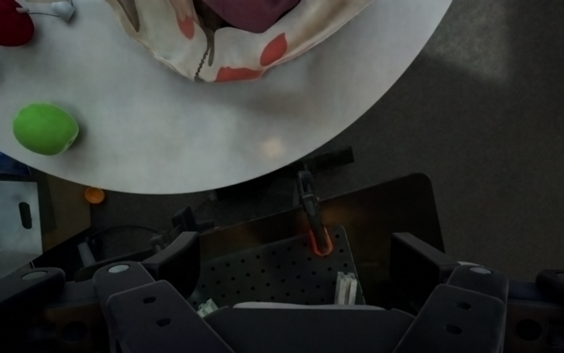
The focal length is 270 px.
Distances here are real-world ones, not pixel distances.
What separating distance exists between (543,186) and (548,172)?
6.3 centimetres

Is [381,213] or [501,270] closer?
[381,213]

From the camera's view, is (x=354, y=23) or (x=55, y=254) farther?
(x=55, y=254)

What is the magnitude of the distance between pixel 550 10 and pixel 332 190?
106.0cm

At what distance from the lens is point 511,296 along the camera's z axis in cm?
7.1

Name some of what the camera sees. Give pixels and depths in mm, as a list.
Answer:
- green toy fruit [52,126]: 385 mm

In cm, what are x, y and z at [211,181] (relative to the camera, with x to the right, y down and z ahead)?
(-11.7, 0.9, 45.6)

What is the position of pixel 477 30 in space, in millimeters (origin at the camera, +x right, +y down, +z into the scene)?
(752, -561, 1051)

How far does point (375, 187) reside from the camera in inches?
16.07

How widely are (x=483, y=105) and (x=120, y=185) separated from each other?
130.4 cm

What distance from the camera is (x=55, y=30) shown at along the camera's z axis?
1.359ft

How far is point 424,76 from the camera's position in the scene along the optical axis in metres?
1.094

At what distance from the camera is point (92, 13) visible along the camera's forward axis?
0.407m

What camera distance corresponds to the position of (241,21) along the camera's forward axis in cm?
35.6

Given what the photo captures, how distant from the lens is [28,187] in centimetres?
108.1

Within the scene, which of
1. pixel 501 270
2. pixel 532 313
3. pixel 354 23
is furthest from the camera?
pixel 501 270

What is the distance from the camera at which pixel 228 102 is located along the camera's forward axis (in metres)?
0.427

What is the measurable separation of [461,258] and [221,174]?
128.1cm
